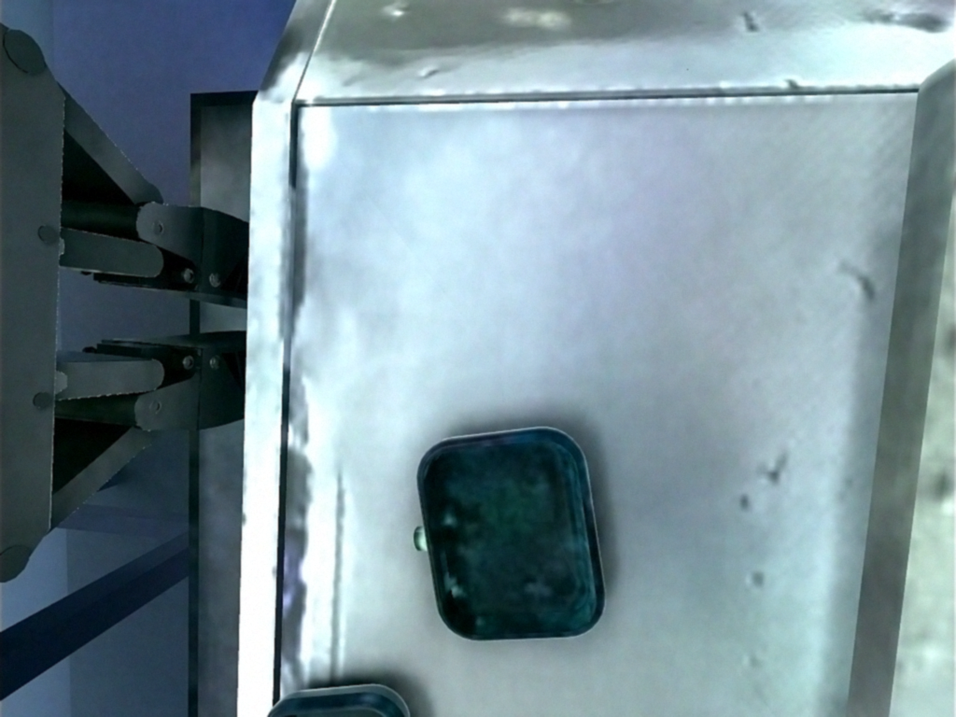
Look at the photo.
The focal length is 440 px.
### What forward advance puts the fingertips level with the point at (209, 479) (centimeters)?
5.3 centimeters along the approach axis.

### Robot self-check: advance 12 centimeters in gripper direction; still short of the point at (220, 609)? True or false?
False

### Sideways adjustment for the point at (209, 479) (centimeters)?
It's 6.8 centimeters to the left.

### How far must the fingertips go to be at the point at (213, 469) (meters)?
0.114 meters.

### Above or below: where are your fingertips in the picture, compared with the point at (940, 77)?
The fingertips appear below the point at (940, 77) in the picture.

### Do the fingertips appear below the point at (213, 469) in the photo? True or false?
False.

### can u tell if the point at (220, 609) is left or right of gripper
I'm going with left.

